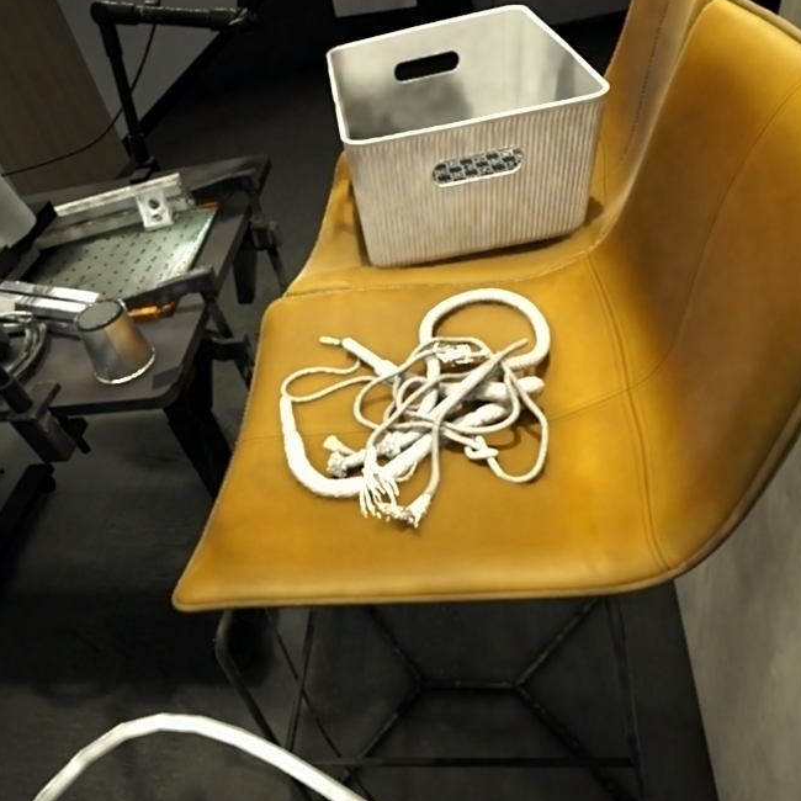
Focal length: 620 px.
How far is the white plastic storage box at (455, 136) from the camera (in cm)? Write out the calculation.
Real size: about 27.9 cm
Edge pixels: (347, 158), (604, 107)
Size in pixels = sqrt((604 - 347)^2 + (158 - 107)^2) = 262 px
Depth = focal length * real size / size in pixels = 620 * 27.9 / 262 = 66.0 cm
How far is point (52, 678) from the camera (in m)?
1.371
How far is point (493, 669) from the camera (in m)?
1.180
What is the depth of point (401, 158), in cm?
69.0
